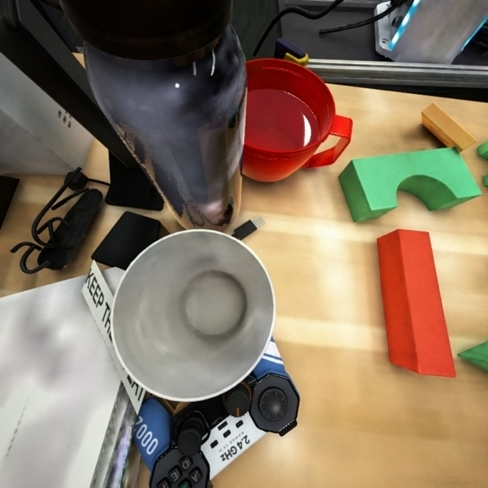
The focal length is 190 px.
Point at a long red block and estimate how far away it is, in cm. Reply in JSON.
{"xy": [417, 309], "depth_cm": 20.1}
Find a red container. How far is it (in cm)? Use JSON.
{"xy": [278, 86], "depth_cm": 26.2}
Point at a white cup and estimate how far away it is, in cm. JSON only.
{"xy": [202, 290], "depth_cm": 23.3}
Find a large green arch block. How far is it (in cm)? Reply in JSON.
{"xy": [454, 178], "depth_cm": 25.0}
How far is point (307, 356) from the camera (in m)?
0.220
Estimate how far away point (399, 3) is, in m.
0.368
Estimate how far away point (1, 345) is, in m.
0.165
